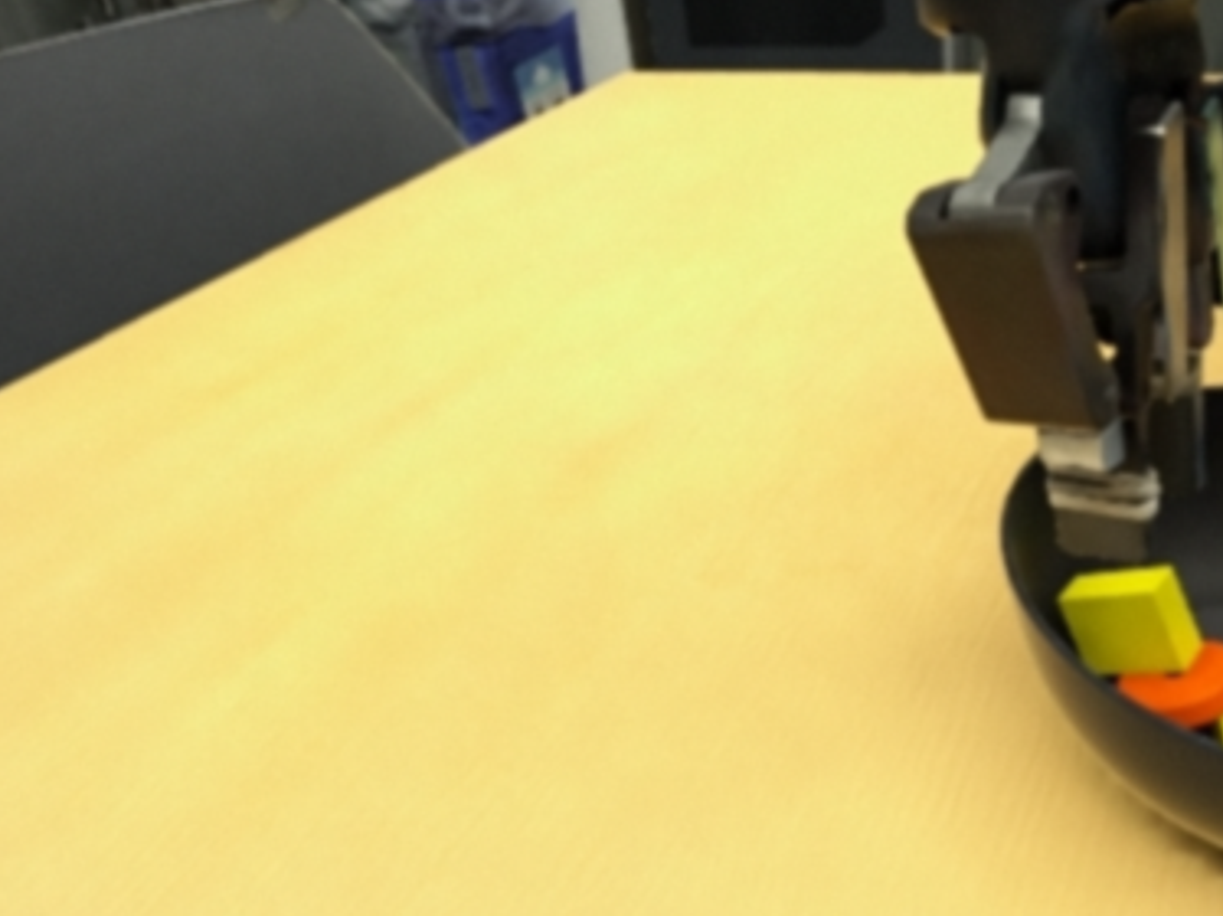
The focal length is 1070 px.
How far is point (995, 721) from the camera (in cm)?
33.5
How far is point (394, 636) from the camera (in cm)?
40.0
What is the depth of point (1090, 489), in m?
0.253
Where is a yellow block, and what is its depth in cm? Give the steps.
Location: (1103, 616)
Endpoints: (1069, 630), (1189, 618)
Apparent size = sqrt((1189 - 1069)^2 + (630 - 618)^2) = 121 px
Actual size ≈ 3.5 cm
Depth = focal length * actual size / apparent size = 1070 * 3.5 / 121 = 31.0 cm
